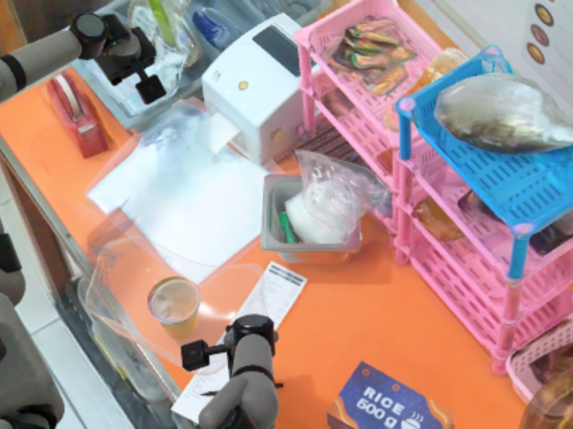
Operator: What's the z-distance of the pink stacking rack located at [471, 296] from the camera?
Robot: 2.39 m
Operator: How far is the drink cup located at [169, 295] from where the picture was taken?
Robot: 2.33 m
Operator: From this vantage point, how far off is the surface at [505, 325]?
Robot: 2.15 m
